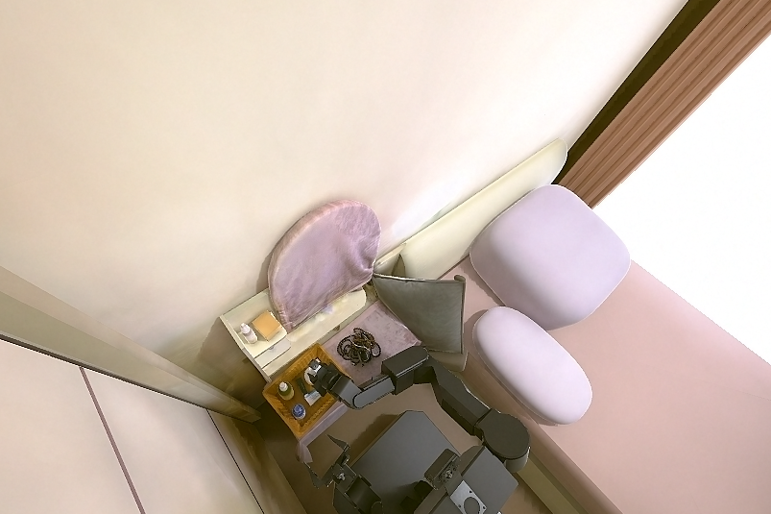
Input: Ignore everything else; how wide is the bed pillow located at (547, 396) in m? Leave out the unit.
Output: 0.34
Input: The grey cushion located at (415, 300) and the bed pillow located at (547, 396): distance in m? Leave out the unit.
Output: 0.75
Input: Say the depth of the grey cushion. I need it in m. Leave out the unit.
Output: 1.29
